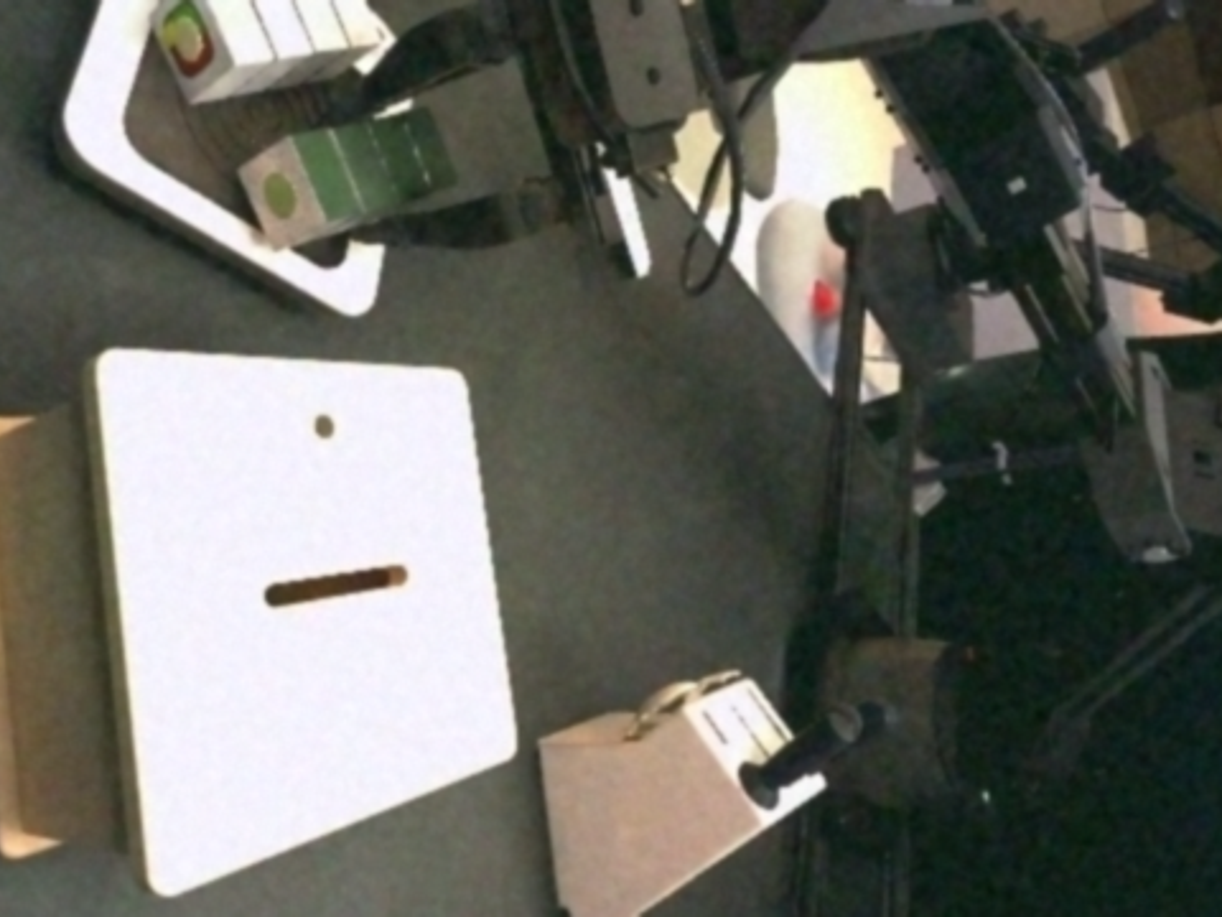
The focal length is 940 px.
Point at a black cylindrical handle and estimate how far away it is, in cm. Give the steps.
Position in the image: (759, 788)
Edge pixels: (748, 794), (839, 716)
Size in pixels = √((839 − 748)² + (794 − 716)²) = 120 px
True size ≈ 5.7 cm
Depth = focal length × true size ÷ size in pixels = 940 × 5.7 ÷ 120 = 44.6 cm
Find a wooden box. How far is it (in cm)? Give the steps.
Position in the image: (166, 676)
Edge pixels: (213, 354), (257, 862)
Size in pixels = √((257 − 213)² + (862 − 354)²) = 510 px
True size ≈ 14.9 cm
Depth = focal length × true size ÷ size in pixels = 940 × 14.9 ÷ 510 = 27.5 cm
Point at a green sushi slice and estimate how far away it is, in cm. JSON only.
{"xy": [390, 146], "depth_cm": 39.9}
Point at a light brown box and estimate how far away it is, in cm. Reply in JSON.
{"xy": [607, 862], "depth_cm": 48.7}
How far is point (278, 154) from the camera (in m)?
0.367
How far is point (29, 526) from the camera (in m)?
0.303
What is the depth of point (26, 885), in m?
0.323
